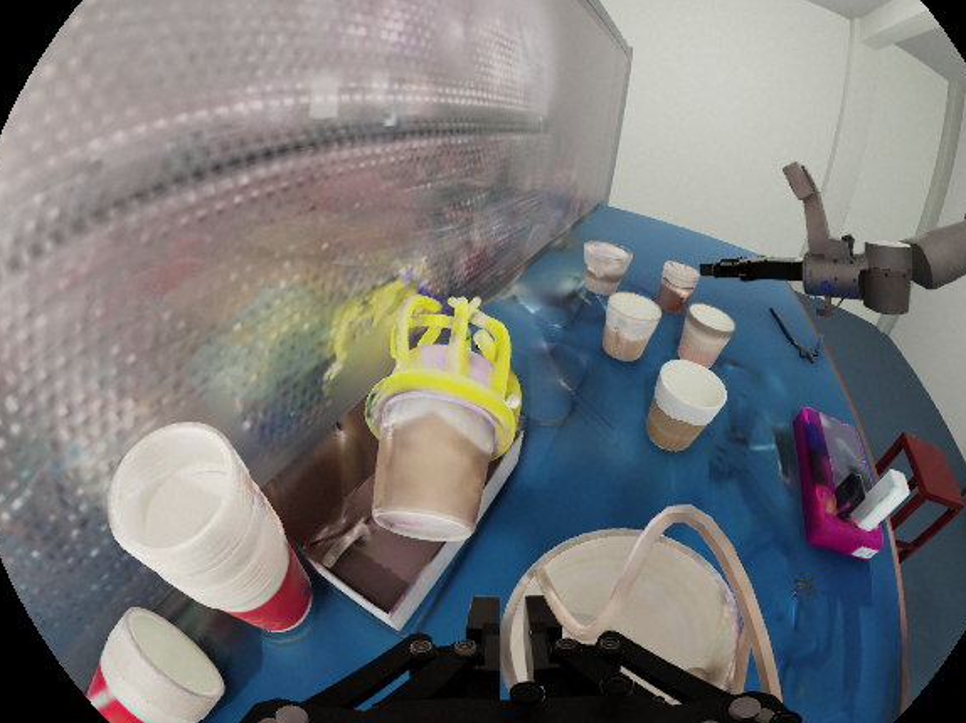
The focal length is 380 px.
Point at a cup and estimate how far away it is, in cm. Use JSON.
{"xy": [429, 481], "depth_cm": 17.5}
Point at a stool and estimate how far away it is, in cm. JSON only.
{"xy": [912, 448], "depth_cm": 67.5}
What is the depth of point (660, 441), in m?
0.33
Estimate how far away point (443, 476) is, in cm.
17.9
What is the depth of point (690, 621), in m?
0.09
